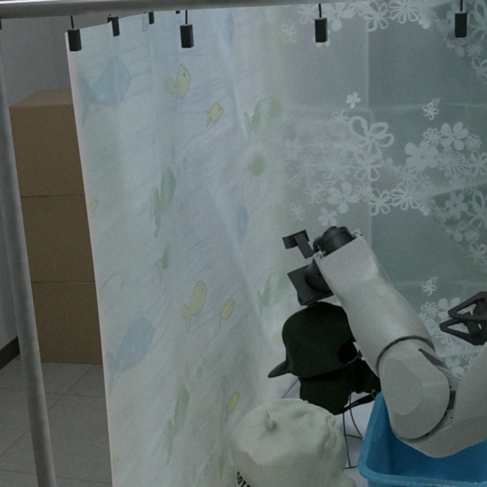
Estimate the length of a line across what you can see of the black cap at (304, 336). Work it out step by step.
True size ≈ 13.2 cm
Opposite edges: (295, 312), (318, 374)
Size in the image = √((318 − 295)² + (374 − 312)²) = 66 px
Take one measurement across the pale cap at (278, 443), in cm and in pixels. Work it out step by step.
True size ≈ 14.9 cm
Opposite edges: (229, 440), (323, 447)
Size in the image = √((323 − 229)² + (447 − 440)²) = 94 px
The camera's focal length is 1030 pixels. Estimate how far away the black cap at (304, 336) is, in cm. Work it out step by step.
Depth = focal length × true size ÷ size in the image = 1030 × 13.2 ÷ 66 = 206.0 cm
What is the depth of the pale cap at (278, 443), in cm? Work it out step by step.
Depth = focal length × true size ÷ size in the image = 1030 × 14.9 ÷ 94 = 163.3 cm
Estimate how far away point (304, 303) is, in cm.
189.2
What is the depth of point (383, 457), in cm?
184.8
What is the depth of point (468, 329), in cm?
194.7
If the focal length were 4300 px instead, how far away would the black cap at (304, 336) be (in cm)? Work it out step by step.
Depth = focal length × true size ÷ size in the image = 4300 × 13.2 ÷ 66 = 860.0 cm
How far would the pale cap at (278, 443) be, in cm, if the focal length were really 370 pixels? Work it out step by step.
Depth = focal length × true size ÷ size in the image = 370 × 14.9 ÷ 94 = 58.6 cm
